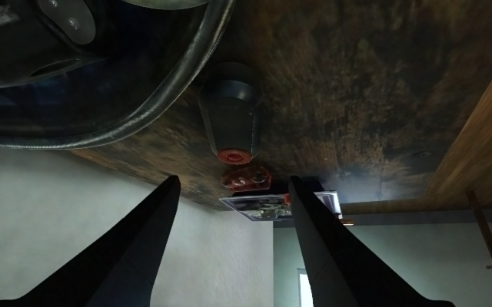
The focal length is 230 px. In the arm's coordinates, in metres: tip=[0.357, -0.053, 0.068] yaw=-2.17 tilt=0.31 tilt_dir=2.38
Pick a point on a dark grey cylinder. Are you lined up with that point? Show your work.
Dark grey cylinder: at (227, 84)
Where the gripper would land: (238, 126)
Error right in the picture ≈ -0.005 m
Error up in the picture ≈ 0.032 m
Picture right, in the arm's axes = (cos(yaw), sin(yaw)) = (cos(-2.17), sin(-2.17)) = (-0.564, -0.826)
Picture up, in the arm's axes = (-sin(yaw), cos(yaw)) = (0.826, -0.564)
Move = error right × picture right + error up × picture up = -0.005 × (-0.564, -0.826) + 0.032 × (0.826, -0.564) = (0.029, -0.014) m
Target = tip + move = (0.357, -0.053) + (0.029, -0.014) = (0.386, -0.067) m
Length of the move = √(0.029² + (-0.014)²) = 0.032 m
Lined up (within 0.02 m)? 0.032 ≥ 0.02, so no
